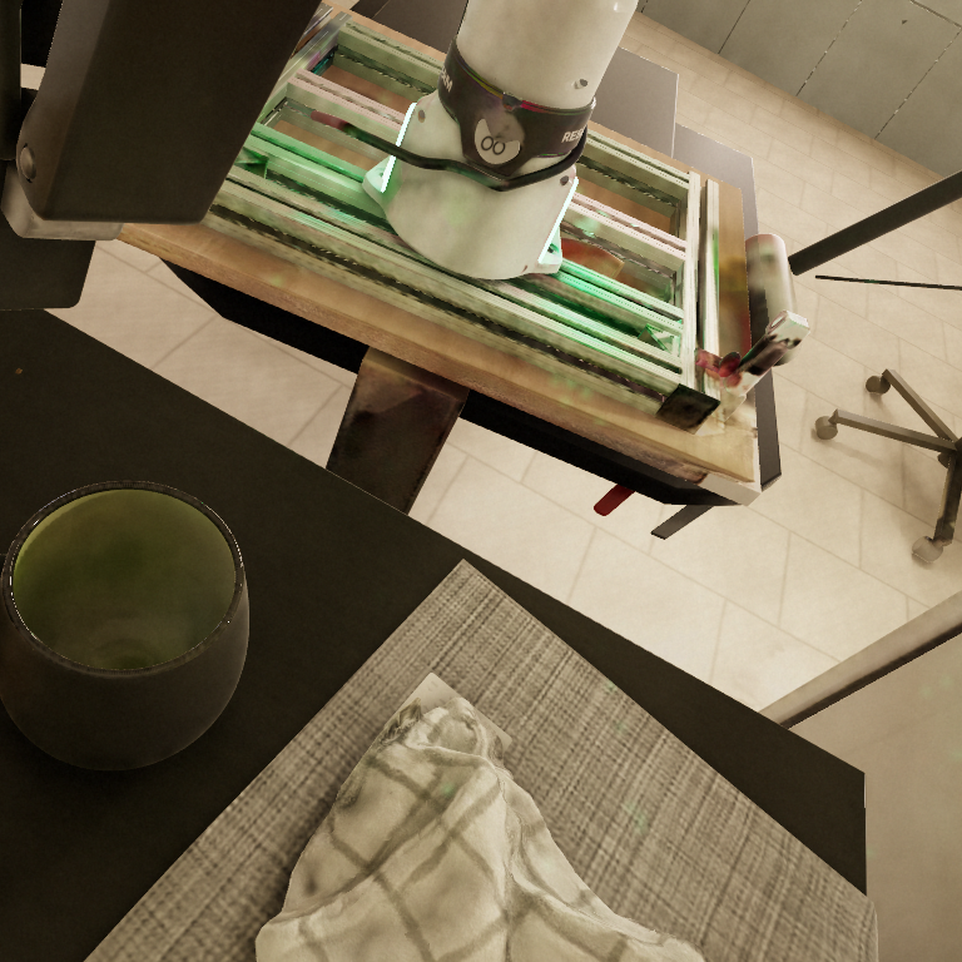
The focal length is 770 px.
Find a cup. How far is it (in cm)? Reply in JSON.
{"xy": [69, 595], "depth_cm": 36.7}
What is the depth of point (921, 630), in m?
0.722
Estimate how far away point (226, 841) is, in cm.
34.7
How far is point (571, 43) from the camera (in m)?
0.510
